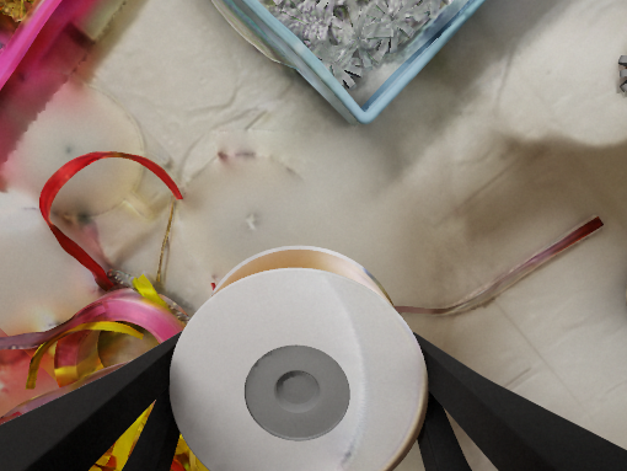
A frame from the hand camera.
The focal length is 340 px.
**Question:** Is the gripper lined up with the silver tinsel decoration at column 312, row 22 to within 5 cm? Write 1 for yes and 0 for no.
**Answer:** 0

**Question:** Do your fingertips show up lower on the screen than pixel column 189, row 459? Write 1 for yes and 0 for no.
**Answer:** 0.

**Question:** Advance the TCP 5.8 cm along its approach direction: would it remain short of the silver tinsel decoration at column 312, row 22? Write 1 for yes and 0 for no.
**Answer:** 1

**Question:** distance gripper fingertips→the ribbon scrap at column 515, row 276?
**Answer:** About 14.3 cm.

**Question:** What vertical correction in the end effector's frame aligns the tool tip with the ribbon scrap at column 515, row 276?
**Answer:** Down: 1.7 cm.

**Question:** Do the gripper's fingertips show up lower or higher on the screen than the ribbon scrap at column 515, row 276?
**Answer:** Lower.

